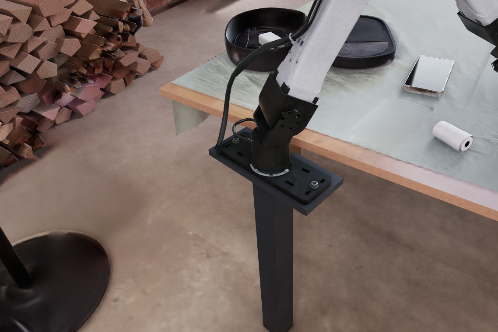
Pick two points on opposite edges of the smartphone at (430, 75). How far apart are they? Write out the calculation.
Actual span ≈ 8.1 cm
Opposite edges: (410, 71), (448, 79)
Apparent span = √((448 − 410)² + (79 − 71)²) = 39 px
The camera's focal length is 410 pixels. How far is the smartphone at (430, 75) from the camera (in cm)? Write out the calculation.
Depth = focal length × actual span ÷ apparent span = 410 × 8.1 ÷ 39 = 85.2 cm
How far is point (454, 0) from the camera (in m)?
1.344
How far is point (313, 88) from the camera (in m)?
0.579
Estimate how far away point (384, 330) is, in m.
0.970
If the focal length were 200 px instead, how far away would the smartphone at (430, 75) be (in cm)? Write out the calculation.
Depth = focal length × actual span ÷ apparent span = 200 × 8.1 ÷ 39 = 41.5 cm
